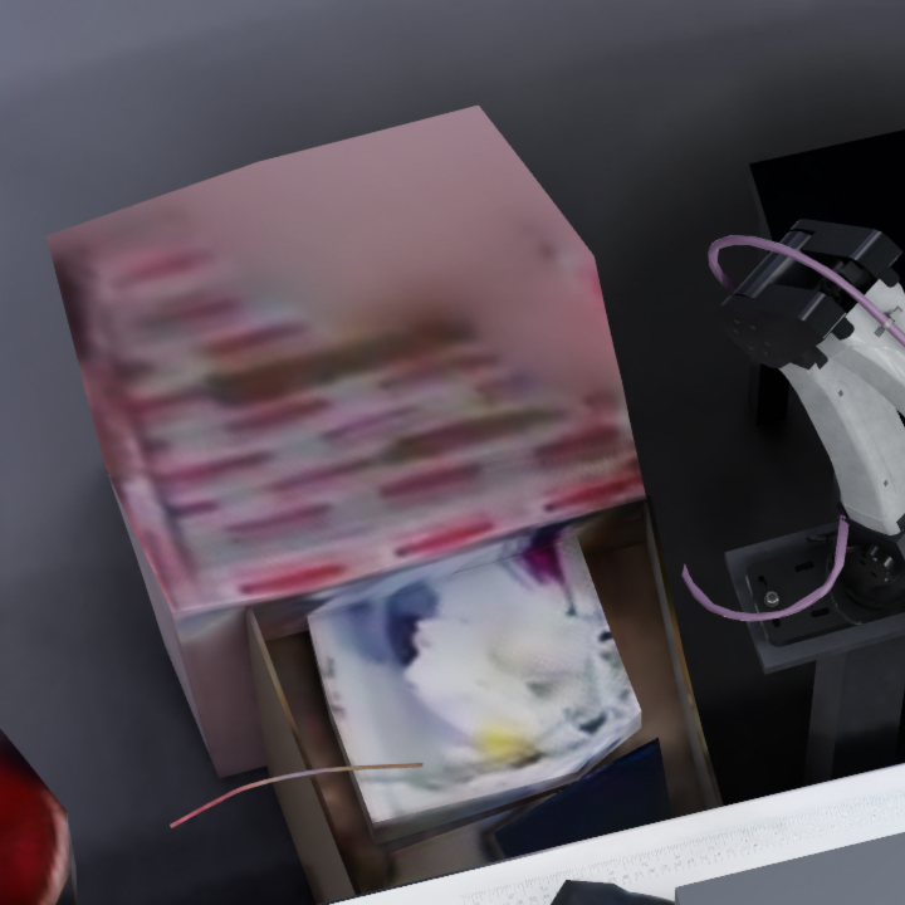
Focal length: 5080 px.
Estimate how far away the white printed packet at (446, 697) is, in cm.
433.4
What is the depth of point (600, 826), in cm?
426.4
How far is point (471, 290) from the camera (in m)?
4.42
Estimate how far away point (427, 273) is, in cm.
443.1
